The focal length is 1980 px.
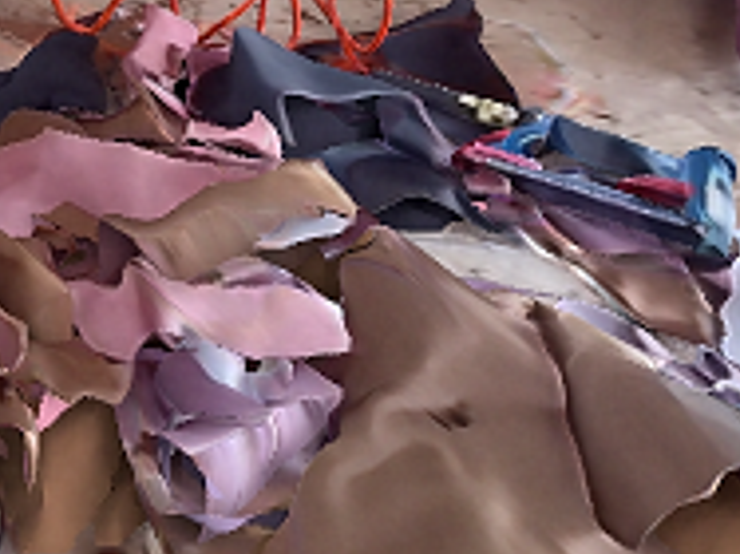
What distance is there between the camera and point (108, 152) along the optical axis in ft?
4.926

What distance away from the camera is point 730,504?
1.284 meters

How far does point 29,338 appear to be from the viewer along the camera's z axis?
4.354ft

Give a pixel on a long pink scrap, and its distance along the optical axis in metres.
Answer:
(187, 310), 1.366 metres

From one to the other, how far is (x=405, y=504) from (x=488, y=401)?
10.8cm

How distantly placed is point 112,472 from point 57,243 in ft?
0.633

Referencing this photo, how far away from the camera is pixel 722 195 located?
5.411 ft

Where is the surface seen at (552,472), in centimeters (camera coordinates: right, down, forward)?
(11.6, 12.5, 129.7)

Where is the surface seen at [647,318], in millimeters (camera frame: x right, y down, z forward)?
(214, 32, 1567)

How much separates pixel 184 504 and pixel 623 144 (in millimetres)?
595

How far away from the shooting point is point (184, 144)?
4.997ft

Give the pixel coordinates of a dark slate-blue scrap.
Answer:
(255, 65)

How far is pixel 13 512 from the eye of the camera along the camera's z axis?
1.283 meters

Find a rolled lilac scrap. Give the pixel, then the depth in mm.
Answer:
(219,449), 1266 mm

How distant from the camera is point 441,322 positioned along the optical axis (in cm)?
137.0

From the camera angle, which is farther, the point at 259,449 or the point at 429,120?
the point at 429,120

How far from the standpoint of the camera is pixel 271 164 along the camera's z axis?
1.477 m

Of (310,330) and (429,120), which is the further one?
(429,120)

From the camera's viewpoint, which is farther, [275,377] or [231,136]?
[231,136]

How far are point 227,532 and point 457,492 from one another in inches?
5.85
